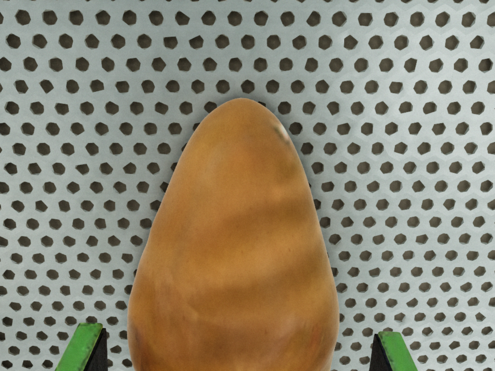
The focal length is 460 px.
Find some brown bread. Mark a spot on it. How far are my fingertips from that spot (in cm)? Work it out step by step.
Where the fingertips would meet: at (239, 333), depth ≈ 15.4 cm
Brown bread: at (188, 299), depth ≈ 13.4 cm
Ahead = object depth − fingertip depth = 13.4 − 15.4 = -2.0 cm
Right of the fingertips ≈ -1.4 cm
Down from the fingertips ≈ -1.6 cm
Distance = √(ahead² + right² + down²) = √((-2.0)² + (-1.4)² + (-1.6)²) = 2.9 cm
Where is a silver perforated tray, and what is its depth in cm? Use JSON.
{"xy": [239, 52], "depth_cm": 14.7}
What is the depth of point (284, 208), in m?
0.13
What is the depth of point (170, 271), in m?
0.14
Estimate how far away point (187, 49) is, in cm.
14.6
